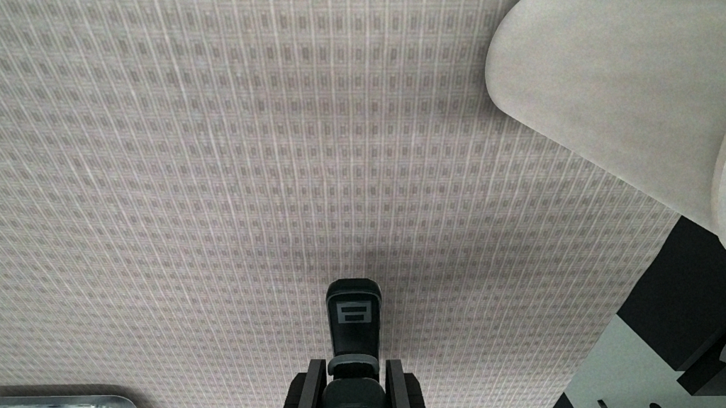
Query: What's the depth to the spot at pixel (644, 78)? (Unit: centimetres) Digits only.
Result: 4.6
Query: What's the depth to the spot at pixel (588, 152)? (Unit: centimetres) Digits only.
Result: 6.9
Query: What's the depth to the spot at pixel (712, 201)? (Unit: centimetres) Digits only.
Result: 3.8
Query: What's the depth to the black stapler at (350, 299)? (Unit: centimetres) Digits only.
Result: 13.7
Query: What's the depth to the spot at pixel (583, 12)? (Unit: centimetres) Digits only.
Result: 6.2
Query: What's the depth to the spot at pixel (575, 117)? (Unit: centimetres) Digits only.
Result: 6.6
